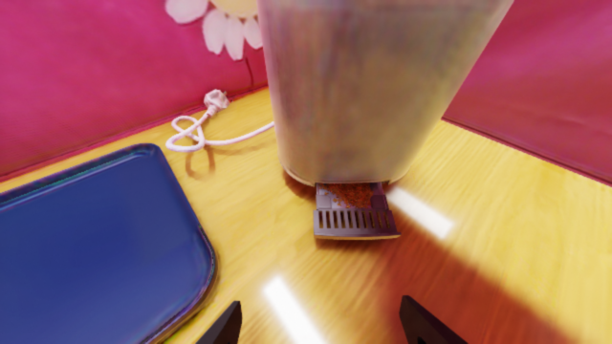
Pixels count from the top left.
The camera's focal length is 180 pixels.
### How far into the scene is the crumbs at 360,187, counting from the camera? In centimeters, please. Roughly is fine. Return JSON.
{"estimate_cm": 17}

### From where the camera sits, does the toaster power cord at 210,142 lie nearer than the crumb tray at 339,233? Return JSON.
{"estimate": false}

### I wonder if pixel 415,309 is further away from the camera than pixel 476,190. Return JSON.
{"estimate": false}

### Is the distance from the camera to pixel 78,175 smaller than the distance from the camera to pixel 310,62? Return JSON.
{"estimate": false}

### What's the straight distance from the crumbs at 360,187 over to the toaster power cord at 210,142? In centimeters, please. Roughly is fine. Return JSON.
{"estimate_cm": 19}

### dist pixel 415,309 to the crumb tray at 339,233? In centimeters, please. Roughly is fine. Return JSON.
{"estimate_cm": 7}

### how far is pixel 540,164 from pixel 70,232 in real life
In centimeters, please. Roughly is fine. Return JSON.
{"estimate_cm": 51}

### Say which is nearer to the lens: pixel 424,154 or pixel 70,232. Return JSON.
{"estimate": "pixel 70,232"}

